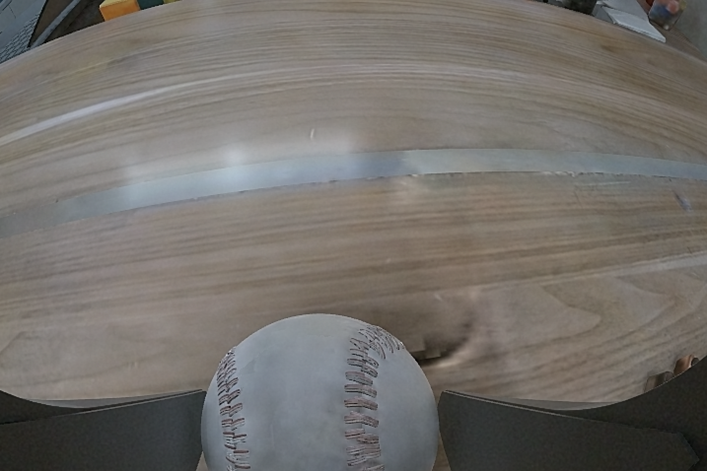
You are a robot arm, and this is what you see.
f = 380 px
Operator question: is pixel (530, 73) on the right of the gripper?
Yes.
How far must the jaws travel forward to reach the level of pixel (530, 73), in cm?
Around 21.8 cm.
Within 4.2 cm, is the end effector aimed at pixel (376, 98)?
No.
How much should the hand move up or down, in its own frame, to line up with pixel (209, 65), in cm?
Up 10.7 cm.
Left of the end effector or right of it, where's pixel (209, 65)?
Left.
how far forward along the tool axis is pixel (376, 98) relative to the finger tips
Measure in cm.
Around 17.4 cm.
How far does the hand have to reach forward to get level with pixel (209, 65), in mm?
Around 212 mm.
